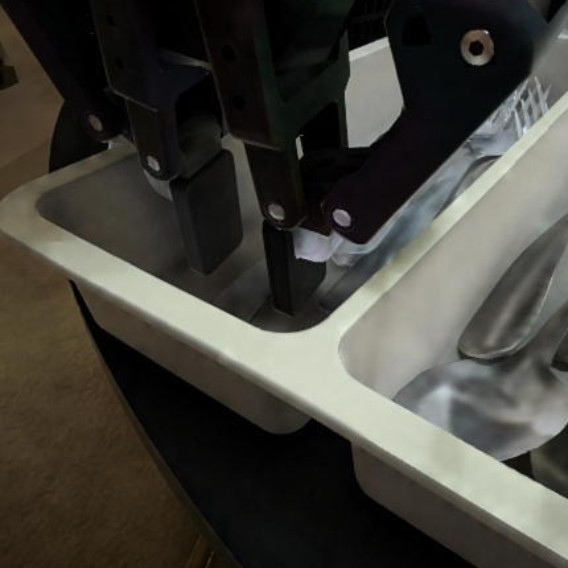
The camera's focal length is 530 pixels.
Along the camera's viewing axis, the spoon at pixel (530, 403) is 13.5 centimeters out.
The direct distance between pixel (139, 246) and the spoon at pixel (530, 403) works out to 12.5 centimeters.
The distance from the camera to pixel (118, 411) is 104.5 centimeters.
Pixel (501, 126) lies at roughly 27.3 centimeters from the camera.
Measured in 3D, the distance from pixel (433, 348) to pixel (501, 126) is 17.6 centimeters.
Measured from the camera, pixel (426, 395) is 13.7 centimeters away.
The direct distance between pixel (470, 309) and pixel (426, 395) works out to 4.1 centimeters.
